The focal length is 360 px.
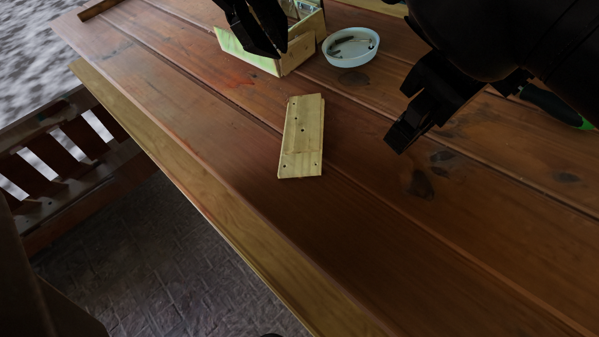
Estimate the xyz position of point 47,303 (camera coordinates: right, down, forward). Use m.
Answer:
(-0.178, 0.095, 0.249)

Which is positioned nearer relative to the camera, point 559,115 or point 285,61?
point 559,115

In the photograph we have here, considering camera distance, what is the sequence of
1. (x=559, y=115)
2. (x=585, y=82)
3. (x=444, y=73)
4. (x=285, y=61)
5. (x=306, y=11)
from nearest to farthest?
(x=585, y=82), (x=444, y=73), (x=559, y=115), (x=285, y=61), (x=306, y=11)

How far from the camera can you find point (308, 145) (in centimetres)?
50.8

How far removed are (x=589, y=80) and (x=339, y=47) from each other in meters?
0.56

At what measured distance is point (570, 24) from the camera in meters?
0.13

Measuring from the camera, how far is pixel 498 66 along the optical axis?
169 millimetres

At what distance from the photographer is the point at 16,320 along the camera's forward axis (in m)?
0.15

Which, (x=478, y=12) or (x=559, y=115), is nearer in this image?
(x=478, y=12)

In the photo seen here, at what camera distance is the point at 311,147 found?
19.85 inches

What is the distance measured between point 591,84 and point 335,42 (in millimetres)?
576

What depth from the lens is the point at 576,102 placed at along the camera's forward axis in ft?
0.50

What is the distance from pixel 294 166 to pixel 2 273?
0.36 meters

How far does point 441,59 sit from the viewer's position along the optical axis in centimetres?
30.8

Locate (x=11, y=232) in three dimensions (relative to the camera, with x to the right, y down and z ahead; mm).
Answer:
(-177, 39, 216)

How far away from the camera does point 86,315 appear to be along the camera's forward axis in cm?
31.0
